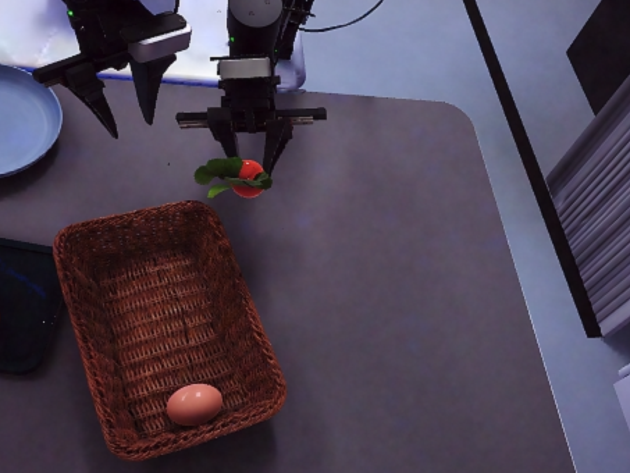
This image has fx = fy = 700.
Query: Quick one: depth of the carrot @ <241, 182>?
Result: 28.7 inches
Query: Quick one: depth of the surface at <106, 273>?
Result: 33.4 inches
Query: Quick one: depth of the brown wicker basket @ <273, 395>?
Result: 30.2 inches
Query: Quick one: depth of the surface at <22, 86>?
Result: 38.4 inches
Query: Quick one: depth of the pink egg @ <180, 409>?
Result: 29.2 inches
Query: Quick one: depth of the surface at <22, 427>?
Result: 29.3 inches
